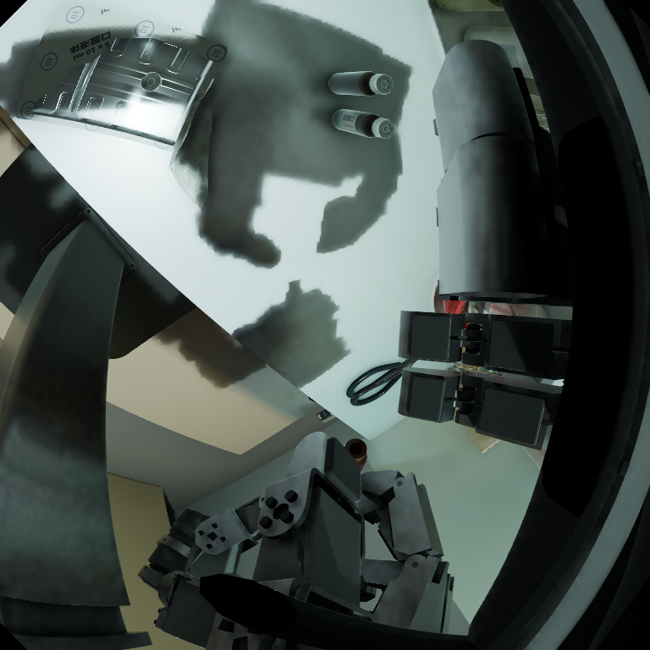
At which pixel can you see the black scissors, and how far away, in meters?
(398, 367), 0.494 meters

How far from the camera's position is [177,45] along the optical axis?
108 mm

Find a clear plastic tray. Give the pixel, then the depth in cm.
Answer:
(150,122), 14.1 cm

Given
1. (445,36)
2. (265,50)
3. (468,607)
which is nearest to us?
(265,50)

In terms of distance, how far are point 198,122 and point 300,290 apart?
7.37 inches

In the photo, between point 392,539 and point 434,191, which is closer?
point 392,539

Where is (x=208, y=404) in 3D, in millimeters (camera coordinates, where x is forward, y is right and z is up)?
(1621, -670, -461)

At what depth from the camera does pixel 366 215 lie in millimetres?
277

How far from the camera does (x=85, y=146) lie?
134 millimetres

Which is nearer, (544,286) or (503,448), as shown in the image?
(544,286)

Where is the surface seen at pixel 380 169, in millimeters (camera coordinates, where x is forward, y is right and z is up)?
(249, 51, 142)

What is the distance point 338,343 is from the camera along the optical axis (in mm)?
389

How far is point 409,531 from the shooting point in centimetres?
13.8

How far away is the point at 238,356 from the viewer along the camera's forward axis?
1.479 metres

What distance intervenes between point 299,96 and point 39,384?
1.175 feet

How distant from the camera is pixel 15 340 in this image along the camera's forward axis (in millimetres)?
228

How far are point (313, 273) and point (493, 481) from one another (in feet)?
1.933

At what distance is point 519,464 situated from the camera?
521 millimetres

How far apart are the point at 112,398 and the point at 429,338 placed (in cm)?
165.2
